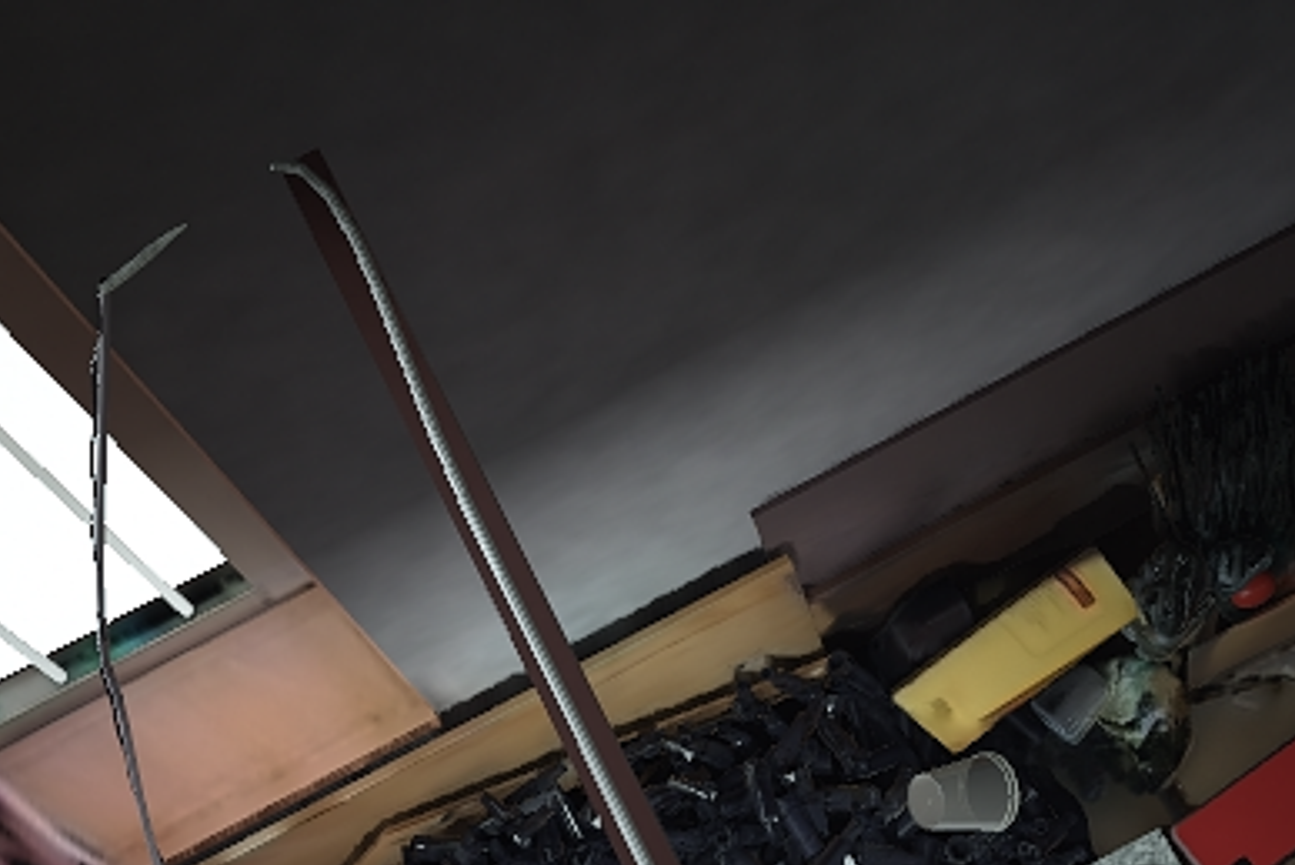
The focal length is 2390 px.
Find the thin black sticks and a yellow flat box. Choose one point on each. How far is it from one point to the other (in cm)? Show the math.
Thin black sticks: pixel (1256, 472), depth ≈ 188.8 cm
Yellow flat box: pixel (999, 656), depth ≈ 196.1 cm
Offset in the image plane ≈ 24.3 cm
Depth offset = 196.1 - 188.8 = 7.3 cm
Total distance = √(offset in the image plane² + depth offset²) = √(24.3² + 7.3²) = 25.4 cm
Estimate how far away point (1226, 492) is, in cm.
192.4
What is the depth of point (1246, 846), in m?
1.985
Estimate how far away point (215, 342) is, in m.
1.313
